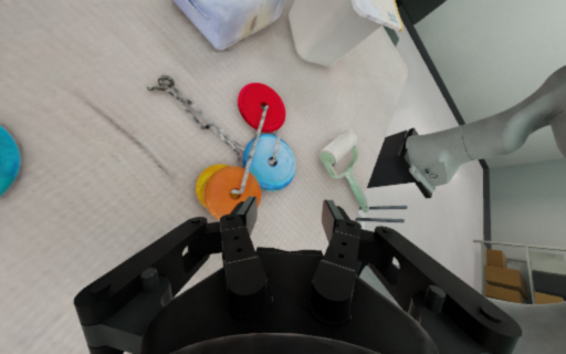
Input: Along the viewing direction, how far away is the yellow disc near (215, 167)? Measure in cm.
Output: 28.0 cm
Input: Say the depth of the red disc near (253, 91). Measure in cm.
Output: 33.9 cm
Input: Which is closer to the camera if you compare the blue disc near (259, 160) and the lint roller near (327, 156)?
Output: the blue disc
Input: ok so the spot at (226, 7) and the spot at (274, 261), which one is further away from the camera in this shot
Output: the spot at (226, 7)
Input: Tell me the distance between the camera and the spot at (563, 99). Measure in cm.
Output: 39.0 cm
Input: At what distance from the camera does the spot at (233, 34) appear? Measure in cm.
Output: 31.5 cm
Input: I want to know how far the spot at (228, 29) is from the camera. Measure in cm.
Output: 29.4 cm
